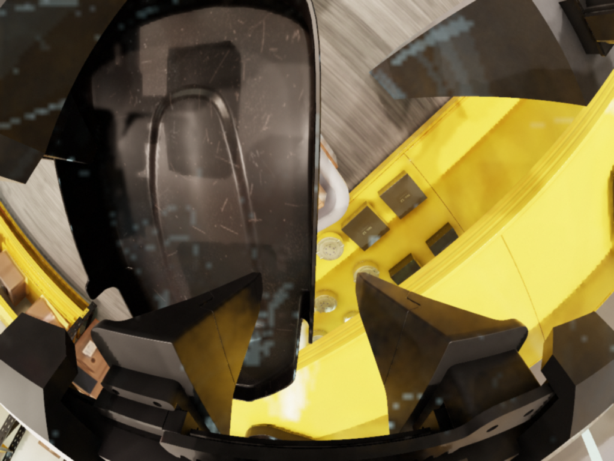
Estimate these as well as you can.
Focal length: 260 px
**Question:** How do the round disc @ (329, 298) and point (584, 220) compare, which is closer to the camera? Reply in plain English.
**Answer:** That would be point (584, 220).

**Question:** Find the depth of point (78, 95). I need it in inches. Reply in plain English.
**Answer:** About 3.6 in.

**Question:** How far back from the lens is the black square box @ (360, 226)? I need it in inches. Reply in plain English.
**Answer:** Roughly 33.1 in.

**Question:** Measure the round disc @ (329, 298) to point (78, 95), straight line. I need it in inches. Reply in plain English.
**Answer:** I get 38.5 in.

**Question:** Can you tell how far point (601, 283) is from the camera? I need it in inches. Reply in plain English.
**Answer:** I'd estimate 13.0 in.

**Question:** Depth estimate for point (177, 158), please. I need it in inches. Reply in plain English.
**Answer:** About 5.1 in.

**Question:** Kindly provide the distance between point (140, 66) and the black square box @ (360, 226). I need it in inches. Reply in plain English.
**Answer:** My estimate is 31.0 in.

